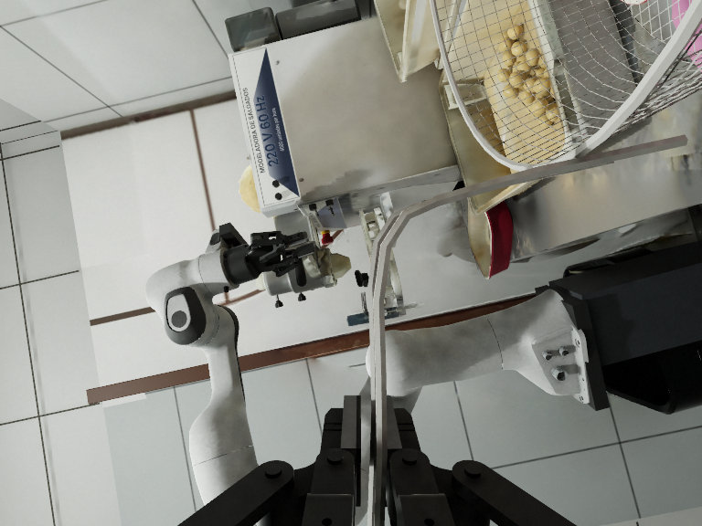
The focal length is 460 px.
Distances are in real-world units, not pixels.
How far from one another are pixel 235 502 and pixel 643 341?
2.996 ft

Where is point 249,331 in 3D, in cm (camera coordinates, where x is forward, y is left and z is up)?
(161.4, 35.1, -24.0)

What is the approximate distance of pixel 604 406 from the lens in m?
0.842

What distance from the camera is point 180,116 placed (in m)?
1.704

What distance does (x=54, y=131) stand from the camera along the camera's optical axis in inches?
68.05

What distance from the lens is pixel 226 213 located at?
1.659 metres

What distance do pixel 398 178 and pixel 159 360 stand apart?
1102 millimetres

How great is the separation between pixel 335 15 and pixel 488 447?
137.1cm

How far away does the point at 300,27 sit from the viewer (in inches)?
46.49

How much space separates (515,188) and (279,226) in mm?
625

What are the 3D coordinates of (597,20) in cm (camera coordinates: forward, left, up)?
(53.0, -28.1, 27.7)

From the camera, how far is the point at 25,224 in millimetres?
1701

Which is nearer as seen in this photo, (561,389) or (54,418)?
(561,389)

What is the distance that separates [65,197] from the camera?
170.2 centimetres

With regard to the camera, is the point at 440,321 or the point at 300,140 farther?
the point at 440,321

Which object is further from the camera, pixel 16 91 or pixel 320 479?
pixel 16 91

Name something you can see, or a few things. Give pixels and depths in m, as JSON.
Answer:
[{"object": "wire frying basket", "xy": [383, 258], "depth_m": 0.133}]

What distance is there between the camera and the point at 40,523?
1597mm
